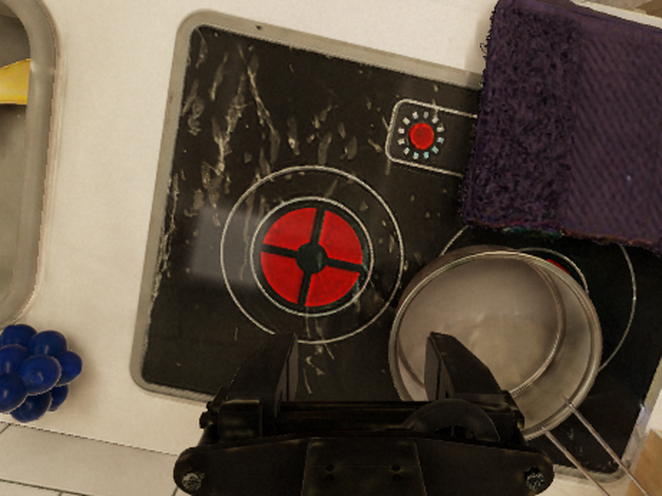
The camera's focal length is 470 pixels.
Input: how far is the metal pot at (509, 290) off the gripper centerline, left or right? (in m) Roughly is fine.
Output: Right: 0.08 meters
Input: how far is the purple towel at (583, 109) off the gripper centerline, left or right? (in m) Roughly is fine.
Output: Right: 0.10 meters
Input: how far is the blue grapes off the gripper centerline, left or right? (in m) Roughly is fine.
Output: Left: 0.15 meters
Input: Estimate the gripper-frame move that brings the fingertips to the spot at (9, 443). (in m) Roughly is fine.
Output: Left: 0.18 meters, down: 0.07 meters, forward: 0.04 meters
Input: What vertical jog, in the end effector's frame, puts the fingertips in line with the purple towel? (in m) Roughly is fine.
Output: Up: 0.10 meters
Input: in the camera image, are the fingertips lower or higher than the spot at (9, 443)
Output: Higher
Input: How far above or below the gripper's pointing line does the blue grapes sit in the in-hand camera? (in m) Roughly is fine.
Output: Down: 0.02 meters
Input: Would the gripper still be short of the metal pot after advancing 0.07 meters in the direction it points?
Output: No
